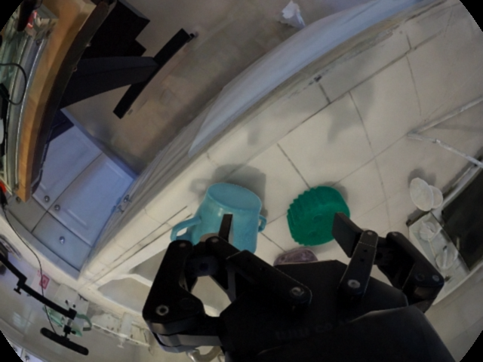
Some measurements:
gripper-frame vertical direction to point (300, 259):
down
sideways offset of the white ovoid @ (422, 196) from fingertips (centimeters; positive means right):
25.2
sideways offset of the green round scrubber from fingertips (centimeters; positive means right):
5.3
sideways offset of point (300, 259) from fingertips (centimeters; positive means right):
7.0
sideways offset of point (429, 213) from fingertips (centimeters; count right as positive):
37.0
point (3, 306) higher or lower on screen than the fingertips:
lower
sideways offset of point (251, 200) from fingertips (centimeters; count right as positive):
-2.6
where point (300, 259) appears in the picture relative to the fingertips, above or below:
below
